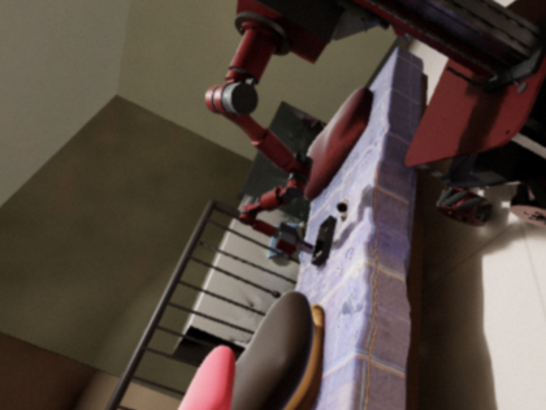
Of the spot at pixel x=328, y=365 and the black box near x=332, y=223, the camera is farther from the black box near x=332, y=223.
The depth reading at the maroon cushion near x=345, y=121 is 187cm.
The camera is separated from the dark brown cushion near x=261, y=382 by 111cm.
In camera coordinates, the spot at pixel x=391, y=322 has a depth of 113cm.
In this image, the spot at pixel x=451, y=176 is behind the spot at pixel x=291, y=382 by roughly 43cm.
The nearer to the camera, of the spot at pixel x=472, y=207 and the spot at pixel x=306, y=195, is the spot at pixel x=472, y=207.
